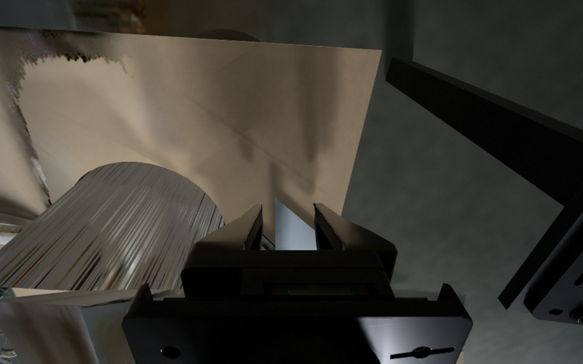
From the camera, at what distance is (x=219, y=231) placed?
12.9 centimetres

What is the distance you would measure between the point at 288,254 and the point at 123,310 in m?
0.08

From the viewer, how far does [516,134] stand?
297 mm

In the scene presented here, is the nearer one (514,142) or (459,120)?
(514,142)

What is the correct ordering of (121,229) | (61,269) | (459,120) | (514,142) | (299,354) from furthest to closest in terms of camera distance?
(459,120) > (514,142) > (121,229) > (61,269) > (299,354)

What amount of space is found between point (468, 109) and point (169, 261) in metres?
0.36

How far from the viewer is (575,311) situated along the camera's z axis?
0.779 ft

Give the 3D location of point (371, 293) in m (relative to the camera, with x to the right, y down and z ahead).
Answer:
(0.025, 0.035, 0.100)

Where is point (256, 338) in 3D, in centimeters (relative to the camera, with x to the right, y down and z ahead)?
(-1.0, 4.4, 8.8)

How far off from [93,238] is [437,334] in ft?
0.45

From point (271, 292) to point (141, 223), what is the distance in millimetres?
94

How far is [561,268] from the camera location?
0.732 ft

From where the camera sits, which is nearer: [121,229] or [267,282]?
[267,282]

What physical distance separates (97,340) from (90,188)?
0.277ft

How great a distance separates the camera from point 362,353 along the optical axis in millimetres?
89

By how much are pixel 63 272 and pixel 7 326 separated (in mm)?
34

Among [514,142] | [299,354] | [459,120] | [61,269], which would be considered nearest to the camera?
[299,354]

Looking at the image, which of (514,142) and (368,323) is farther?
(514,142)

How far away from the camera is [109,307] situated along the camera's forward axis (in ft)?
0.41

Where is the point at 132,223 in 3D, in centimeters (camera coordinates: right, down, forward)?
(-7.9, 2.1, 15.5)

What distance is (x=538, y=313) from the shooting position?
0.24 m

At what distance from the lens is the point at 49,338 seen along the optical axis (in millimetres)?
125

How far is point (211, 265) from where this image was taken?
103 millimetres
